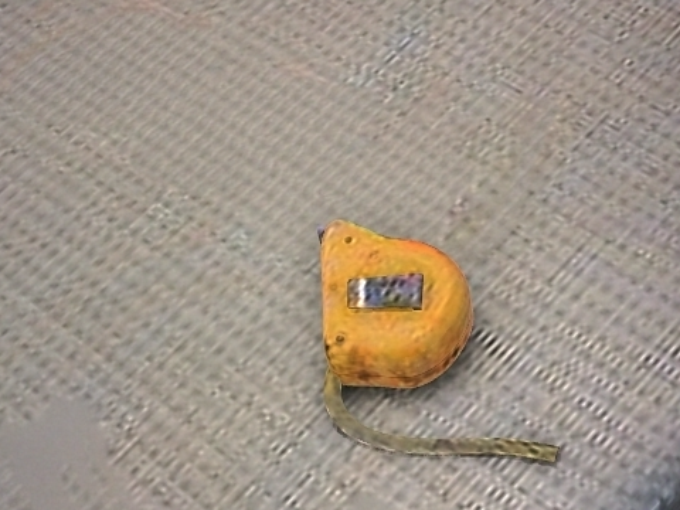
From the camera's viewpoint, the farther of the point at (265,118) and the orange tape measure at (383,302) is the point at (265,118).
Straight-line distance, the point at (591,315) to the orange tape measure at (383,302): 9.8 centimetres.
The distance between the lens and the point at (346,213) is 82.0 centimetres.
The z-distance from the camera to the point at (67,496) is 74.9 centimetres.
